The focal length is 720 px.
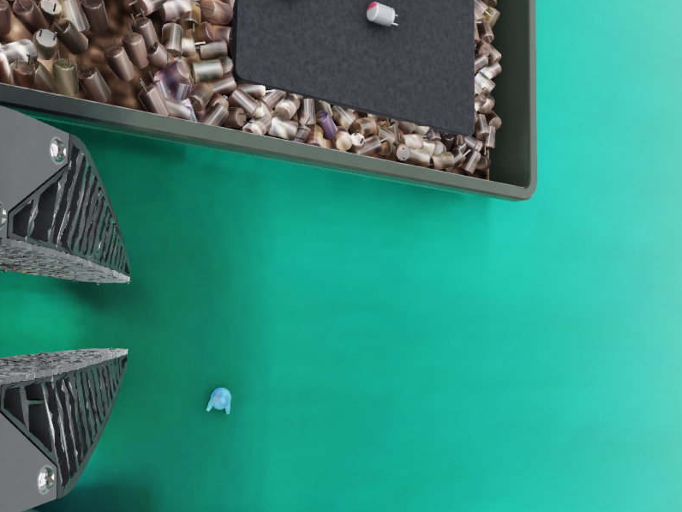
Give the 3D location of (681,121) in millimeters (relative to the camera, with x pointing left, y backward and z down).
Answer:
(-206, -432, -81)

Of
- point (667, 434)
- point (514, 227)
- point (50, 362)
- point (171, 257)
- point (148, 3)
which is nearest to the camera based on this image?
point (50, 362)

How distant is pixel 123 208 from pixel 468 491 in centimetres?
18.5

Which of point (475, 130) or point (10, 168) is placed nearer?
point (10, 168)

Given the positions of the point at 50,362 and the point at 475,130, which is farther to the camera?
the point at 475,130

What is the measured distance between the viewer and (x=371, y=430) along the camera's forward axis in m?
0.28

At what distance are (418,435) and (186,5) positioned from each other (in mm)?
181

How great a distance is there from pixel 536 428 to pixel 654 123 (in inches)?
7.77

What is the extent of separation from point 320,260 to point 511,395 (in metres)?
0.12

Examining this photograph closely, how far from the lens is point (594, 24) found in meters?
0.39

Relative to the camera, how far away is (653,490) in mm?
387

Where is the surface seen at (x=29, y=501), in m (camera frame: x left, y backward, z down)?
(0.059, -0.137, 0.046)

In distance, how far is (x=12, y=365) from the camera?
5.98 inches

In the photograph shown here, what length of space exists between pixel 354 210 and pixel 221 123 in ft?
0.24

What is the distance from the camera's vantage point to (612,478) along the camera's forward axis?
366mm

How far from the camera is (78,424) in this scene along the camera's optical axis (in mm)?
156

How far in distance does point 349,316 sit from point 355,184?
0.05 metres

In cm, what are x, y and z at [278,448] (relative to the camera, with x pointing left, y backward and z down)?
(2.2, -25.2, 6.7)

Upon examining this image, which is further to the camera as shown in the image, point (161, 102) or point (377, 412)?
point (377, 412)

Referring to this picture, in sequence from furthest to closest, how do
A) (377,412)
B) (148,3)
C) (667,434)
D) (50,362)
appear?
(667,434), (377,412), (148,3), (50,362)

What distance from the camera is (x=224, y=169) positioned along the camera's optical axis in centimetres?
24.8

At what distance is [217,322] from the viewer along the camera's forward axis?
24.2cm

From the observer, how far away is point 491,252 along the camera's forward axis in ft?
1.06
